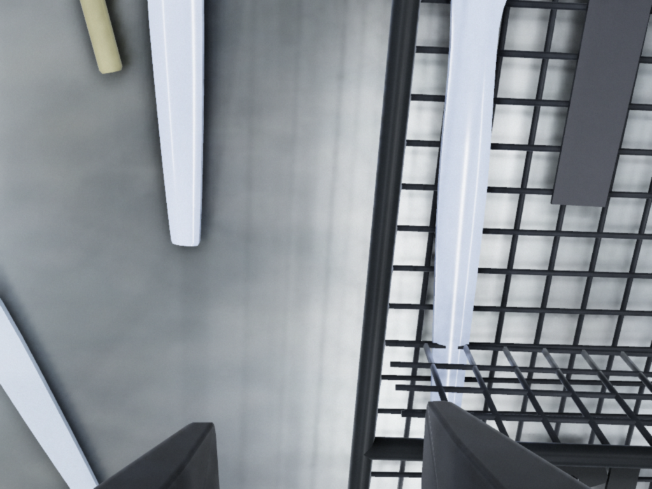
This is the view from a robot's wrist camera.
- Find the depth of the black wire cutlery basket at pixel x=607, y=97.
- The black wire cutlery basket at pixel x=607, y=97 lies at roughly 14.0 centimetres from the camera.
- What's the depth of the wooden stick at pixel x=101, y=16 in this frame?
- Relative to the camera, the wooden stick at pixel x=101, y=16 sits at a depth of 13.2 centimetres.
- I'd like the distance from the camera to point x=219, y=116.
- The depth at point x=219, y=116 is 14.4 centimetres.
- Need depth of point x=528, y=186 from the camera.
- Point x=528, y=186 is at a depth of 15.2 centimetres.
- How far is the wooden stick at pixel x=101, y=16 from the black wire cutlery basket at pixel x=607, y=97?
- In the real scene, the wooden stick at pixel x=101, y=16 and the black wire cutlery basket at pixel x=607, y=97 are separated by 10.3 centimetres, point to point.
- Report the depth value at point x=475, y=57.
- The camera sees point x=475, y=57 at a depth of 13.3 centimetres.
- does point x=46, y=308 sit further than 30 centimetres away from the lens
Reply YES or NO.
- NO.
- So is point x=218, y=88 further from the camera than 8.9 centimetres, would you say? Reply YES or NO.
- YES.
